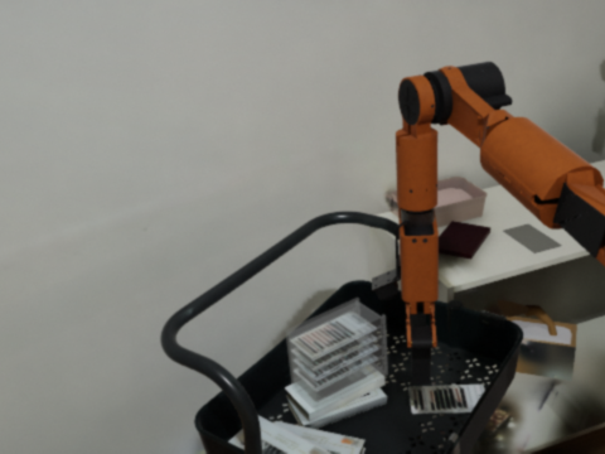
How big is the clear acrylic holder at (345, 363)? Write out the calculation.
True span ≈ 13.3 cm
Edges: (291, 376), (386, 332)
Span in the image = sqrt((386 - 291)^2 + (376 - 332)^2) = 105 px
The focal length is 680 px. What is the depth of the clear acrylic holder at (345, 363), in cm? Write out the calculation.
Depth = focal length * true span / span in the image = 680 * 13.3 / 105 = 86.1 cm
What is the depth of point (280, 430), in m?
0.820
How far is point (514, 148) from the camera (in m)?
0.576
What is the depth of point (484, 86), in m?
0.689
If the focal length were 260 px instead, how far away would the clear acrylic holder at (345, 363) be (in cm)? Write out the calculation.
Depth = focal length * true span / span in the image = 260 * 13.3 / 105 = 32.9 cm
